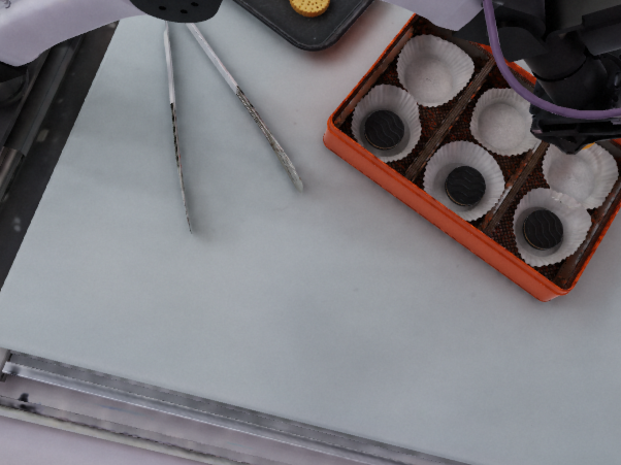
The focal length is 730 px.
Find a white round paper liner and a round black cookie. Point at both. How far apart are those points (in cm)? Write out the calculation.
White round paper liner: pixel (576, 218), depth ≈ 84.3 cm
Round black cookie: pixel (461, 189), depth ≈ 82.2 cm
Difference across the image ≈ 13.9 cm
Depth difference = 84.3 − 82.2 = 2.1 cm
Total distance = √(difference across the image² + depth difference²) = √(13.9² + 2.1²) = 14.1 cm
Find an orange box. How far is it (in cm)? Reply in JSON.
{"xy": [521, 275], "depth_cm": 79.0}
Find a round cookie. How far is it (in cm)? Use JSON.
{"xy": [307, 3], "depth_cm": 86.4}
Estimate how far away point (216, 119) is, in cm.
80.9
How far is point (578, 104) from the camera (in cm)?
67.4
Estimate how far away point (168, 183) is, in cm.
77.6
